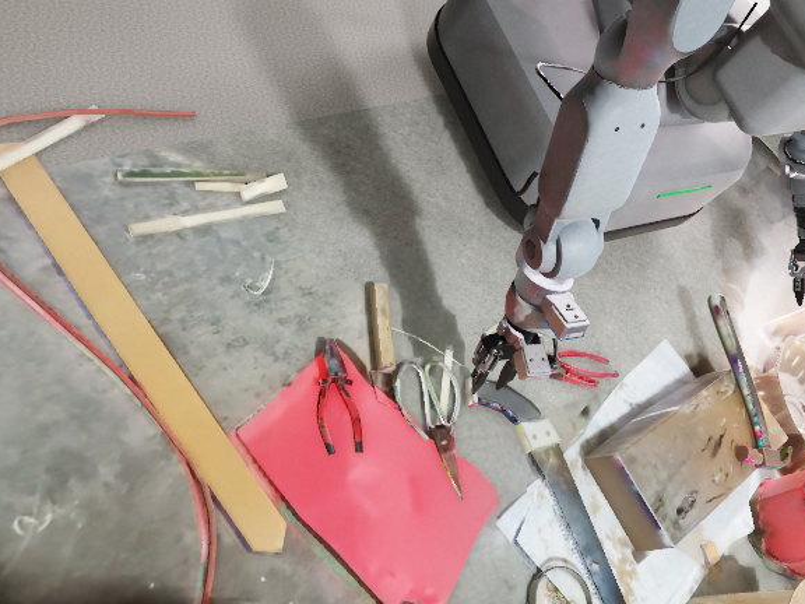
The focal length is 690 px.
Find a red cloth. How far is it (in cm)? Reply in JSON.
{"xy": [405, 558], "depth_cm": 98.7}
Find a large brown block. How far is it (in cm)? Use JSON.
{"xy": [658, 471], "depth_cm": 114.9}
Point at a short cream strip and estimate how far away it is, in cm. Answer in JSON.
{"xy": [267, 186], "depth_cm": 116.2}
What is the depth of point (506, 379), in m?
1.074
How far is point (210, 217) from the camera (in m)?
1.096
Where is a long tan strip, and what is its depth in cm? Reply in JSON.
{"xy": [21, 182], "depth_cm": 99.1}
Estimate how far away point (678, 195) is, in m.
1.317
